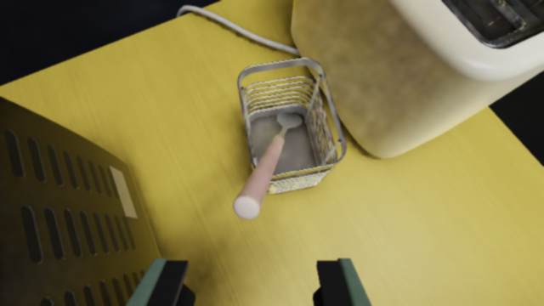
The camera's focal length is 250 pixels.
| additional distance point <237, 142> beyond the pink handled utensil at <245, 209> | 17.2 centimetres. |
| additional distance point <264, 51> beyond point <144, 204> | 6.8 centimetres. |
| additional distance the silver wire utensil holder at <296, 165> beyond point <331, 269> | 19.9 centimetres. |
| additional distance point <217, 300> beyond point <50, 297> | 14.0 centimetres. |
